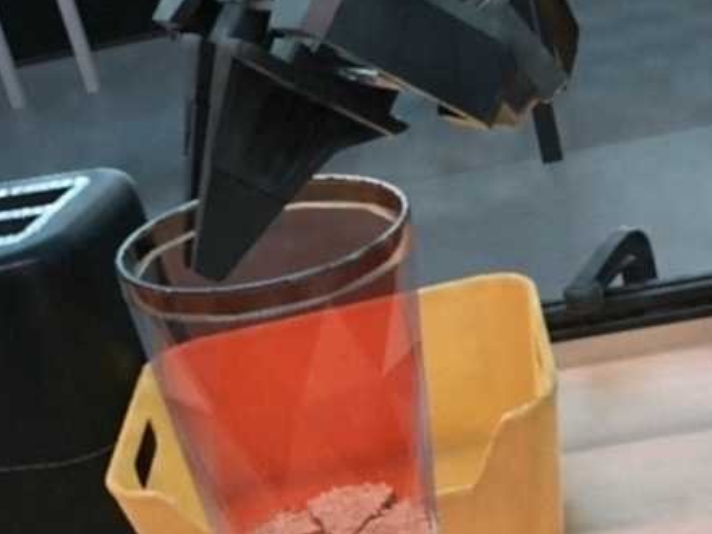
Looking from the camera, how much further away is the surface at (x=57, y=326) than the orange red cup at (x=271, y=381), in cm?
26.9 cm
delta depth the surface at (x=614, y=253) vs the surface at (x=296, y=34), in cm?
43.0 cm
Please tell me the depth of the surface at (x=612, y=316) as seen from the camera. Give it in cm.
81.9 cm
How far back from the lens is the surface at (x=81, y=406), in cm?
69.6 cm
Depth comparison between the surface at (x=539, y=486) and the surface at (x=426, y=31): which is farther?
the surface at (x=539, y=486)
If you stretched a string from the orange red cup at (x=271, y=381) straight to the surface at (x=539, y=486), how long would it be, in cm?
22.8 cm
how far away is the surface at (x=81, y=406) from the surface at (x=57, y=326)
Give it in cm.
4.1 cm
